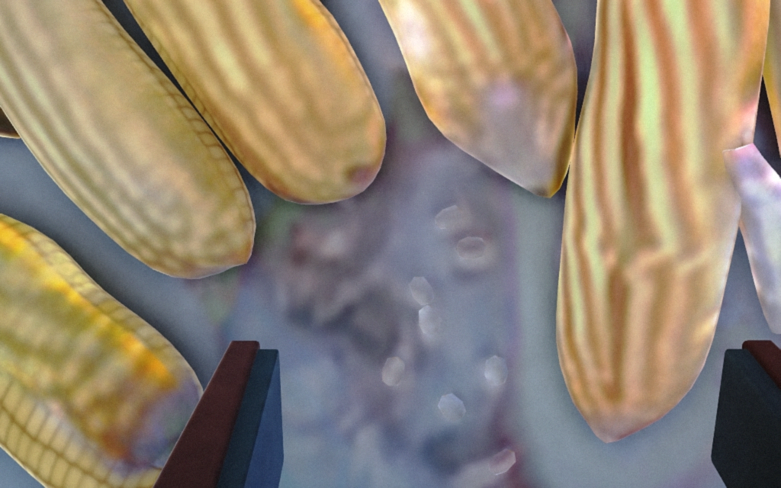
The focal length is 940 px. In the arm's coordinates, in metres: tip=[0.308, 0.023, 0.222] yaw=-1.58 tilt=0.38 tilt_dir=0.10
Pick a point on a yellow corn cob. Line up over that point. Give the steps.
Yellow corn cob: at (252, 60)
Where the gripper would land: (462, 328)
Offset right in the picture ≈ -0.060 m
Offset up in the picture ≈ 0.075 m
Picture right, in the arm's axes = (cos(yaw), sin(yaw)) = (cos(-1.58), sin(-1.58)) = (-0.009, -1.000)
Picture up, in the arm's axes = (-sin(yaw), cos(yaw)) = (1.000, -0.009)
Move = offset right × picture right + offset up × picture up = -0.060 × (-0.009, -1.000) + 0.075 × (1.000, -0.009) = (0.076, 0.059) m
Target = tip + move = (0.308, 0.023) + (0.076, 0.059) = (0.384, 0.082) m
Length of the move = √(0.076² + 0.059²) = 0.096 m
Lined up to begin with (within 0.02 m)? 0.096 ≥ 0.02, so no
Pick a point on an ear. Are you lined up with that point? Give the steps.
Ear: at (124, 142)
Where the gripper would land: (462, 328)
Offset right in the picture ≈ -0.093 m
Offset up in the picture ≈ 0.053 m
Picture right, in the arm's axes = (cos(yaw), sin(yaw)) = (cos(-1.58), sin(-1.58)) = (-0.009, -1.000)
Picture up, in the arm's axes = (-sin(yaw), cos(yaw)) = (1.000, -0.009)
Move = offset right × picture right + offset up × picture up = -0.093 × (-0.009, -1.000) + 0.053 × (1.000, -0.009) = (0.054, 0.093) m
Target = tip + move = (0.308, 0.023) + (0.054, 0.093) = (0.362, 0.116) m
Length of the move = √(0.054² + 0.093²) = 0.108 m
Lined up (within 0.02 m)? 0.108 ≥ 0.02, so no
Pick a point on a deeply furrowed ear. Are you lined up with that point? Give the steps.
Deeply furrowed ear: at (662, 110)
Where the gripper would land: (462, 328)
Offset right in the picture ≈ 0.050 m
Offset up in the picture ≈ 0.060 m
Picture right, in the arm's axes = (cos(yaw), sin(yaw)) = (cos(-1.58), sin(-1.58)) = (-0.009, -1.000)
Picture up, in the arm's axes = (-sin(yaw), cos(yaw)) = (1.000, -0.009)
Move = offset right × picture right + offset up × picture up = 0.050 × (-0.009, -1.000) + 0.060 × (1.000, -0.009) = (0.060, -0.051) m
Target = tip + move = (0.308, 0.023) + (0.060, -0.051) = (0.368, -0.028) m
Length of the move = √(0.060² + (-0.051)²) = 0.079 m
Lined up (within 0.02 m)? 0.079 ≥ 0.02, so no
